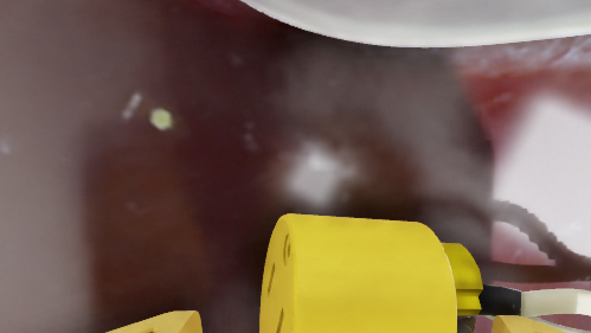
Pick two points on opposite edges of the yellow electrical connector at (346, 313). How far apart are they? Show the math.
True size ≈ 3.7 cm
Endpoints: (260, 308), (456, 320)
Size in pixels = sqrt((456 - 260)^2 + (320 - 308)^2) = 196 px
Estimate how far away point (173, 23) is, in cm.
8.6
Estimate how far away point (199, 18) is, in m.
0.09
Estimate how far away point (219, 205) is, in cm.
9.5
